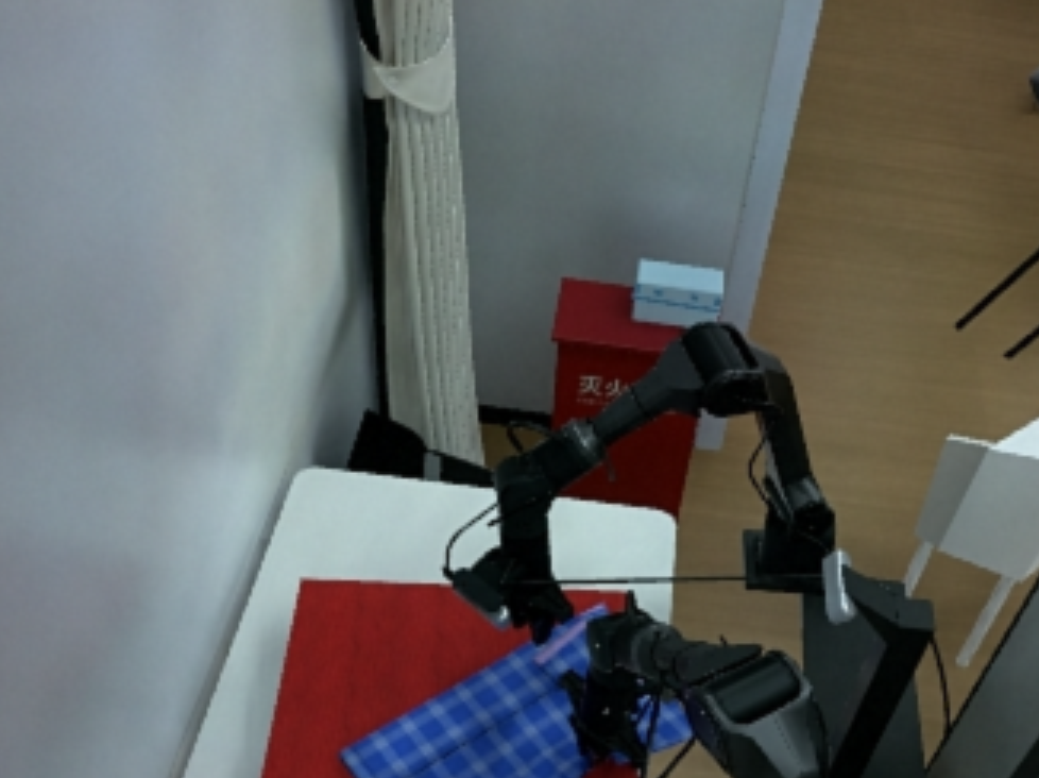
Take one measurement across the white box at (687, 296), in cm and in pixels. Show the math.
Physical size ≈ 17.6 cm
Edge pixels: (634, 289), (719, 301)
Size in pixels = √((719 − 634)² + (301 − 289)²) = 86 px
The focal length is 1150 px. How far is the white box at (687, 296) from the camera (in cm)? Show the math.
Depth = focal length × physical size / size in pixels = 1150 × 17.6 / 86 = 235.3 cm
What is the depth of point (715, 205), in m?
2.46
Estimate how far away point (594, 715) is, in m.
1.28
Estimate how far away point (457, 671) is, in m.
1.50
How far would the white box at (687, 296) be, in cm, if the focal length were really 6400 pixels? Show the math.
Depth = focal length × physical size / size in pixels = 6400 × 17.6 / 86 = 1309.8 cm
